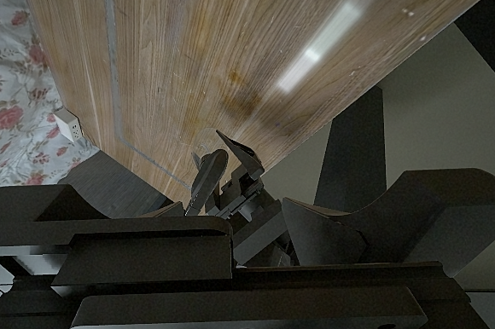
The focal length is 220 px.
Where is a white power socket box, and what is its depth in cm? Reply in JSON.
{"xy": [62, 119], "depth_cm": 82.4}
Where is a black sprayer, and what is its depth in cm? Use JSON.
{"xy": [206, 187], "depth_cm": 26.2}
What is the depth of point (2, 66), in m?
0.553
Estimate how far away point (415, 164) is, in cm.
125.4
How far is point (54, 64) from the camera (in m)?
0.674
